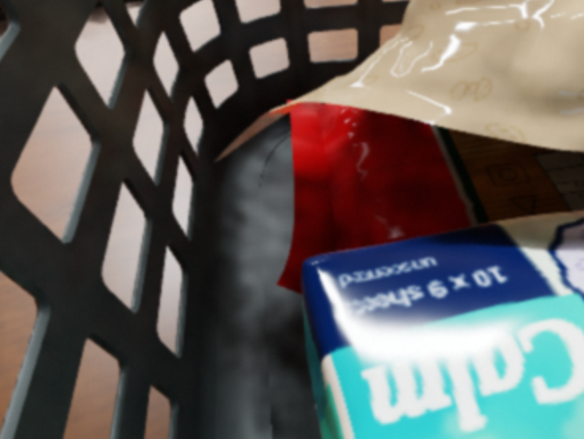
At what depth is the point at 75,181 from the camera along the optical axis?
0.223m

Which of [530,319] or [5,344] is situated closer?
[530,319]

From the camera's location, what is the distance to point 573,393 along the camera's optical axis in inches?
2.19

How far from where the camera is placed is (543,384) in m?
0.057

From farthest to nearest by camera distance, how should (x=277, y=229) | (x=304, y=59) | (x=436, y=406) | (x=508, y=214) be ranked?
(x=304, y=59) > (x=277, y=229) > (x=508, y=214) > (x=436, y=406)

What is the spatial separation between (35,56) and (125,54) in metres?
0.039

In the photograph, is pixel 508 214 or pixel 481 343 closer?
pixel 481 343

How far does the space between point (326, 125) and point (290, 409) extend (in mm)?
96

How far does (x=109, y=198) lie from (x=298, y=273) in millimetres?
48

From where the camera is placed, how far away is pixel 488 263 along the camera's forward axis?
0.073m

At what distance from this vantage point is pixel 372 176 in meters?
0.130

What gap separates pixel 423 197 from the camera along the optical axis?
122mm

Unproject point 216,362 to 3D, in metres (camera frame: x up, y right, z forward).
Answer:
(-0.039, -0.019, 0.122)

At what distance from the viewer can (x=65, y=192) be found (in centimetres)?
21.9

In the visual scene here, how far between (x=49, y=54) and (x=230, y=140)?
103 mm

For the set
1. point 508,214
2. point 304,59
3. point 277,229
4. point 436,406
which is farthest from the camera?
point 304,59

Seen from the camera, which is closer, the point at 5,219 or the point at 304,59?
the point at 5,219

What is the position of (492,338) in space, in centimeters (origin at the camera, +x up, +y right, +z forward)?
(-1.9, 3.2, 6.3)

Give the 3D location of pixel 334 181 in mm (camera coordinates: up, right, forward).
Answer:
(12, 15, 140)

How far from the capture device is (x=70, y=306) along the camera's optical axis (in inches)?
2.67

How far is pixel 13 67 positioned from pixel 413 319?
6.9 centimetres

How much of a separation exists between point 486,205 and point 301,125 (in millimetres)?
72

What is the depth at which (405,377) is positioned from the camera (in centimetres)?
6.2
